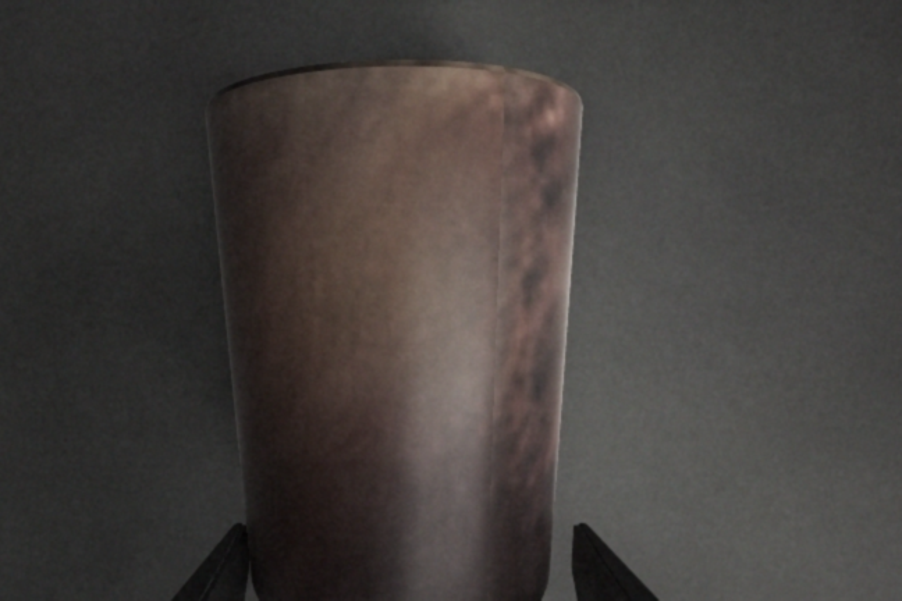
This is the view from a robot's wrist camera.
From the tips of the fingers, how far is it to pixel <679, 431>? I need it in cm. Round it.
~10 cm
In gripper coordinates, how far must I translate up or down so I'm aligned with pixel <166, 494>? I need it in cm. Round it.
1 cm down
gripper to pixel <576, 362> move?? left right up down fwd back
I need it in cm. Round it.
5 cm right, then 3 cm up, then 5 cm forward
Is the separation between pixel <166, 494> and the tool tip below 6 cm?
no
